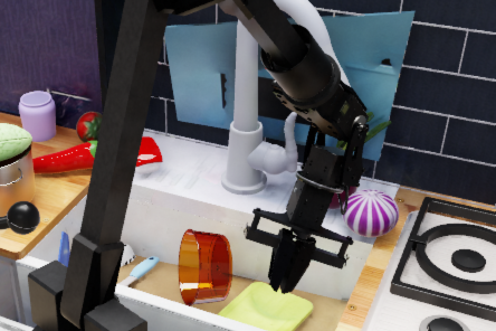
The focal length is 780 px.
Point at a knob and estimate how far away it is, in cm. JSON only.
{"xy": [440, 329], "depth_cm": 69.1}
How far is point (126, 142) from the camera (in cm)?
50.6
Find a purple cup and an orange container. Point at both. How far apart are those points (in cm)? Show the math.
Purple cup: pixel (39, 124), depth ≈ 99.6 cm
Orange container: pixel (196, 284), depth ≈ 89.4 cm
Gap in the image plane ≈ 27.4 cm
Depth gap = 99.6 − 89.4 = 10.2 cm
Distance = √(gap in the image plane² + depth gap²) = √(27.4² + 10.2²) = 29.2 cm
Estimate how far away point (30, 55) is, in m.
1.002
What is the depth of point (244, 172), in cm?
88.5
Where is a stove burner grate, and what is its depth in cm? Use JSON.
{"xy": [412, 243], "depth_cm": 78.3}
